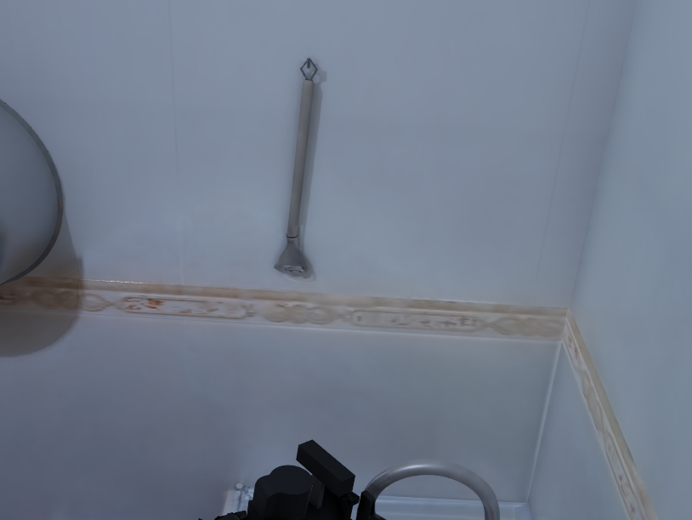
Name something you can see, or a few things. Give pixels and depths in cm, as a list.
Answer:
- faucet spout (477, 487): 112.5 cm

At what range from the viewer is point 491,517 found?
3.765ft

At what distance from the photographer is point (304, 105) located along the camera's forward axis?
1182 millimetres

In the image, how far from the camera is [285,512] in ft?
3.297

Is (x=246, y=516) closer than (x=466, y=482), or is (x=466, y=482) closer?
(x=246, y=516)

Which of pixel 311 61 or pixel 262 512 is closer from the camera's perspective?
pixel 262 512

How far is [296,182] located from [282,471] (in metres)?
0.449

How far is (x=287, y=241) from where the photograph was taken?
1.297m

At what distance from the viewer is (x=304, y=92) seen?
1174 millimetres

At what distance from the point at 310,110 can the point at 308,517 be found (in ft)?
1.916

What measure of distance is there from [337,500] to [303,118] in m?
0.556

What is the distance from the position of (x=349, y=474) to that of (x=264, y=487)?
11.4 cm

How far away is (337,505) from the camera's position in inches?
42.72

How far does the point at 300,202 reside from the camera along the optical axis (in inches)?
49.70

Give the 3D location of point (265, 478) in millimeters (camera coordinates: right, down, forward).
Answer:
(-103, 279, 1010)

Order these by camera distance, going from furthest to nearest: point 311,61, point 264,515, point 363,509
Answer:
point 311,61 → point 363,509 → point 264,515

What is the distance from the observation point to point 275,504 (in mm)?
997

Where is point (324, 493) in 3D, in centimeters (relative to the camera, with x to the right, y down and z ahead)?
(-3.0, 32.6, 110.3)
